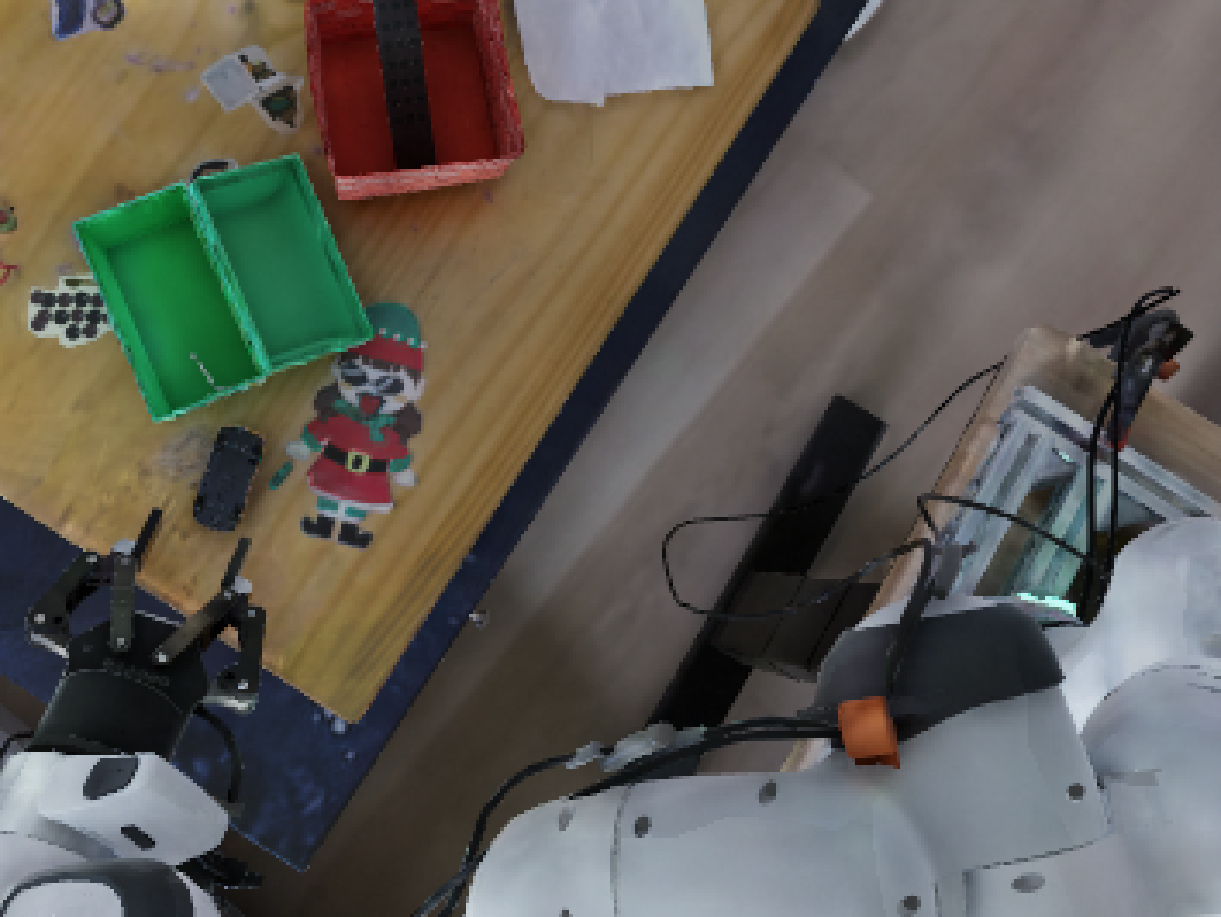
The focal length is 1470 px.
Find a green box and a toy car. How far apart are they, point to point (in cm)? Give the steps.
Green box: pixel (277, 291), depth: about 98.9 cm
Toy car: pixel (229, 494), depth: about 96.0 cm
Gap across the image: about 13.7 cm
Depth gap = 98.9 - 96.0 = 2.9 cm
Distance = sqrt(gap across the image^2 + depth gap^2) = sqrt(13.7^2 + 2.9^2) = 14.0 cm
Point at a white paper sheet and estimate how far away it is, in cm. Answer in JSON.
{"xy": [636, 15], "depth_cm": 104.3}
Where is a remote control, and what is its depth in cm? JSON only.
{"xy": [415, 143], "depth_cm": 99.3}
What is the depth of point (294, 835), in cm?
146.6
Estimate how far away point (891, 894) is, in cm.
55.2
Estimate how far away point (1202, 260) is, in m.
2.065
